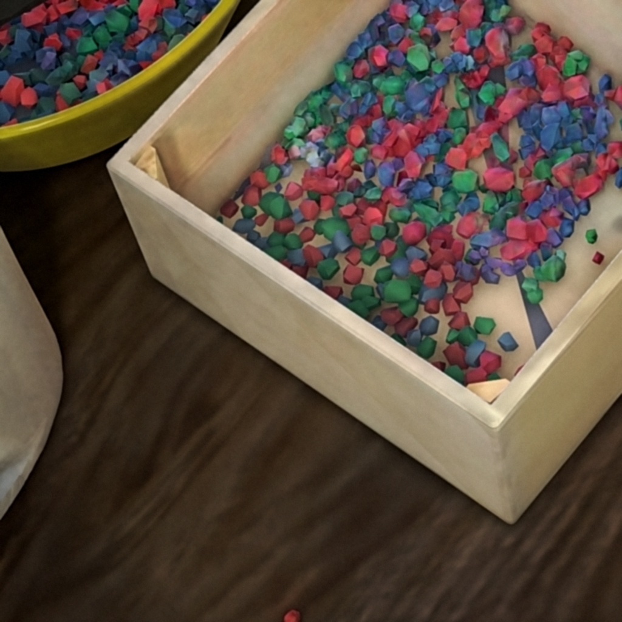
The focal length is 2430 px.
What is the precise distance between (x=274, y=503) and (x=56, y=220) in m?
0.115

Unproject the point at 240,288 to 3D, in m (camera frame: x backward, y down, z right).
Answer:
(-0.647, -0.006, -0.019)

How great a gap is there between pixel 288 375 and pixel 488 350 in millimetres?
57

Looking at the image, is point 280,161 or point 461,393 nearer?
point 461,393

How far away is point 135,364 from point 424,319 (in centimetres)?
8.3

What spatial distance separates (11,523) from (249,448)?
0.069 meters

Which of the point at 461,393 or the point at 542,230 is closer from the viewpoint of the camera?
the point at 461,393

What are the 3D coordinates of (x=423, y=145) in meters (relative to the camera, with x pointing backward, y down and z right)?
(-0.692, -0.047, 0.032)

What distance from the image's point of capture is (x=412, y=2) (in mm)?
714

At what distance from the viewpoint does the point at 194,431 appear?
0.675 meters

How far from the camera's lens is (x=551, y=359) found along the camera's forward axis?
600 millimetres

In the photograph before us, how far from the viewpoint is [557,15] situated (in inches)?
27.44

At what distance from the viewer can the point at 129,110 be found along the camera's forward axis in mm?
677

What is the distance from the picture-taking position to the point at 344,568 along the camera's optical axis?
64.9cm

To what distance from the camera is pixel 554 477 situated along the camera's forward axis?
65.2 centimetres

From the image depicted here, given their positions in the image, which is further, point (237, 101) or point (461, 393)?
point (237, 101)

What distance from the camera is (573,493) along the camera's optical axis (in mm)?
649

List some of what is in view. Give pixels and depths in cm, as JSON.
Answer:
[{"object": "loose gravel", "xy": [476, 51], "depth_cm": 71.0}]
